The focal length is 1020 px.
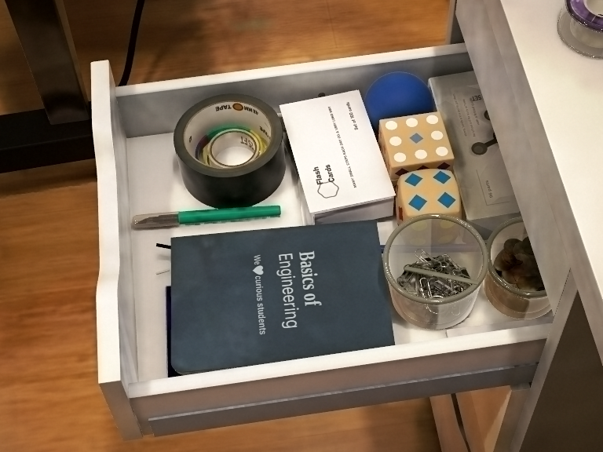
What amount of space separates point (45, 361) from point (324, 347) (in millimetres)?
708

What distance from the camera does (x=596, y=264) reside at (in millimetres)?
584

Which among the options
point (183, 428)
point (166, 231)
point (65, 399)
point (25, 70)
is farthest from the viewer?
point (25, 70)

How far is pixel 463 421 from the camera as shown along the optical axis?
3.749 feet

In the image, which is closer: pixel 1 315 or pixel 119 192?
pixel 119 192

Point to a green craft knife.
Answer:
(184, 220)

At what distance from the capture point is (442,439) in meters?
1.28

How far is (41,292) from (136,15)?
42.1 centimetres

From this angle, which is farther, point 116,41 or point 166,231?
point 116,41

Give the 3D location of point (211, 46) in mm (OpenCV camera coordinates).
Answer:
(-154, -308, 1747)

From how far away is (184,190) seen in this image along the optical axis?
940mm

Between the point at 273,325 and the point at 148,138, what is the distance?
0.26 meters

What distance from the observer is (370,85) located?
0.94 metres

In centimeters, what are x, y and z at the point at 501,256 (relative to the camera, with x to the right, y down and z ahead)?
(16.6, 2.5, 84.2)

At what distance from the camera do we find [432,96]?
3.082ft

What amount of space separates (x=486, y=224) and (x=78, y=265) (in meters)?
0.79

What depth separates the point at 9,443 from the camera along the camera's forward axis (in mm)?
1334

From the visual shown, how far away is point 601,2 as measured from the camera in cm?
68.8
